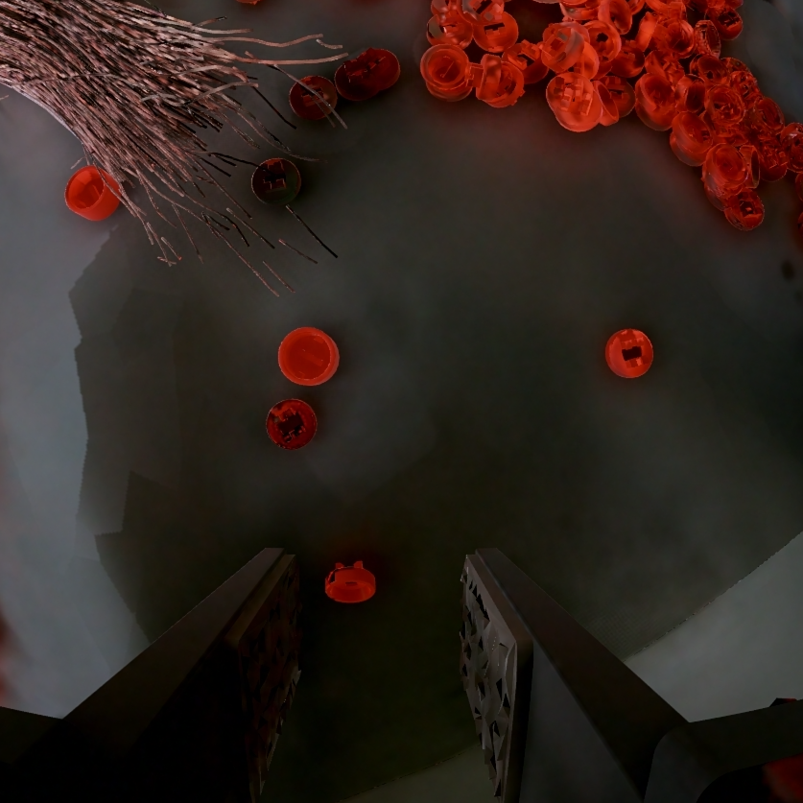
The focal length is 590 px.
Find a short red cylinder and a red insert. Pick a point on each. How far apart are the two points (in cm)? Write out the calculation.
Short red cylinder: at (293, 409), depth ≈ 15.1 cm
Red insert: at (345, 575), depth ≈ 14.7 cm
Gap in the image plane ≈ 4.4 cm
Depth gap = 15.1 − 14.7 = 0.4 cm
Distance = √(gap in the image plane² + depth gap²) = √(4.4² + 0.4²) = 4.4 cm
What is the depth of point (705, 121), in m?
0.14
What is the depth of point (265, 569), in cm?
9.2
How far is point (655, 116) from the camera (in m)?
0.14
